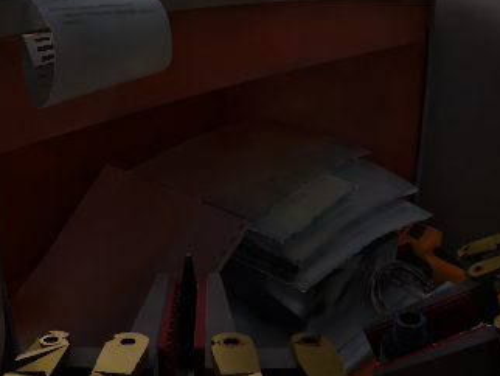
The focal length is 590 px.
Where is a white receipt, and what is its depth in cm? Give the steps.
Position in the image: (115, 19)
Opposite edges: (21, 49), (170, 34)
Size in pixels = sqrt((170 - 21)^2 + (49 - 34)^2) = 150 px
Actual size: about 6.4 cm
Distance = focal length * actual size / size in pixels = 590 * 6.4 / 150 = 25.2 cm
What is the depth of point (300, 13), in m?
0.376
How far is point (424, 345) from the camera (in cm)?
25.6
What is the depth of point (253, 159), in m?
0.561
